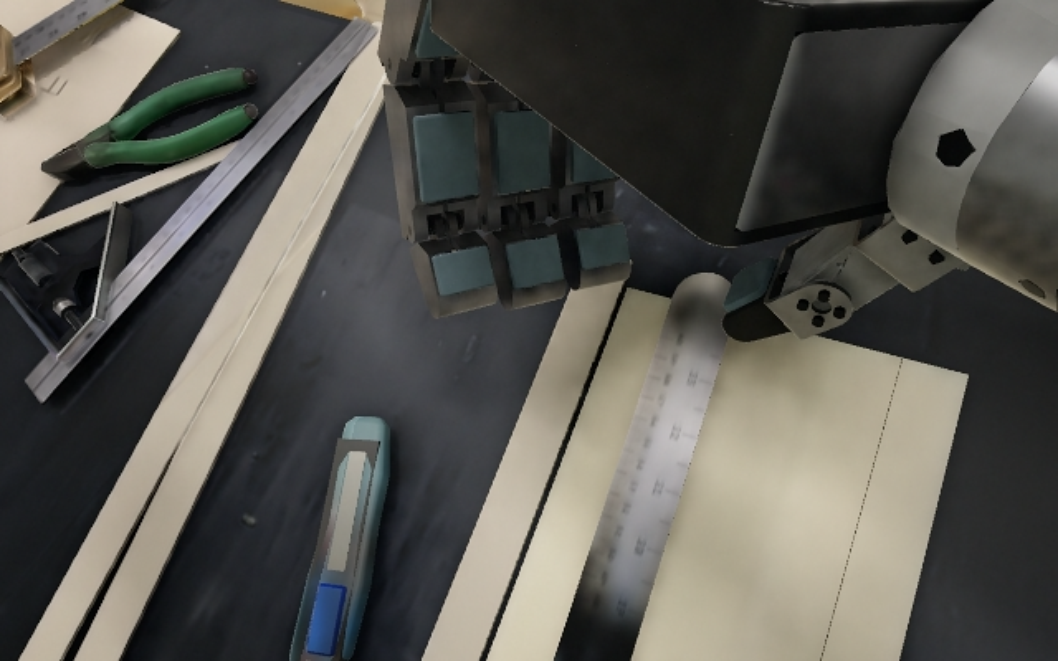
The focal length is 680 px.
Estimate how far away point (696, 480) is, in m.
0.290
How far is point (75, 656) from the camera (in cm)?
34.7
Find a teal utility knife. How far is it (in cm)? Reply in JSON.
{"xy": [359, 523], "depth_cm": 31.4}
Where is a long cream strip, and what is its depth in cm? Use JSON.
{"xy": [60, 637], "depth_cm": 34.7}
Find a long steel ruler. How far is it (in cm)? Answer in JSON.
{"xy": [698, 347], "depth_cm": 30.8}
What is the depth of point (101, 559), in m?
0.357
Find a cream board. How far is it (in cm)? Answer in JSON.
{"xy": [888, 551], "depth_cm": 26.1}
